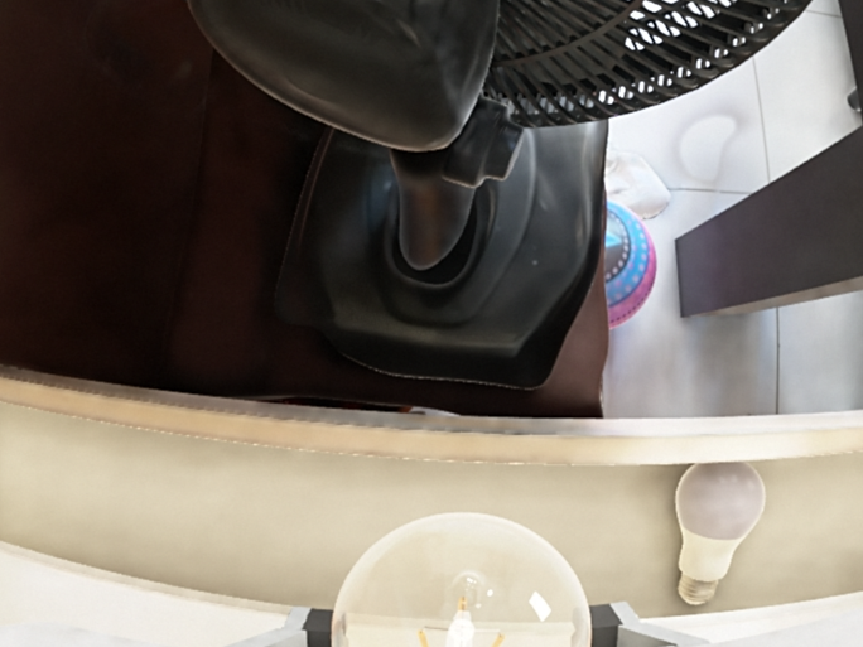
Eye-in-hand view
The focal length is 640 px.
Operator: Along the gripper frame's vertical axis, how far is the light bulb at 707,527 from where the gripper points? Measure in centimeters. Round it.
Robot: 4 down
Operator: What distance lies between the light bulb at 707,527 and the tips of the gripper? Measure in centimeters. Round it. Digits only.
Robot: 26
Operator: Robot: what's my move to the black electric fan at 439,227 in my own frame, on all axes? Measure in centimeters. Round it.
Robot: 0 to the left, 14 up and 20 forward
